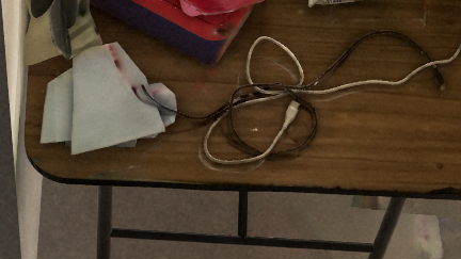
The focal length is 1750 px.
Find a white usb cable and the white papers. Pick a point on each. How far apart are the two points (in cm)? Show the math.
White usb cable: pixel (291, 113), depth ~ 229.8 cm
White papers: pixel (111, 82), depth ~ 226.6 cm
Offset across the image ~ 23.9 cm
Depth offset = 229.8 - 226.6 = 3.2 cm
Straight-line distance = sqrt(offset across the image**2 + depth offset**2) = sqrt(23.9**2 + 3.2**2) = 24.1 cm
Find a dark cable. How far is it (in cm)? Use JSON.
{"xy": [280, 152], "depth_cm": 227.1}
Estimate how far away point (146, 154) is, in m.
2.27
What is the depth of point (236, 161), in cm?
226.2
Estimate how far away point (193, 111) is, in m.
2.30
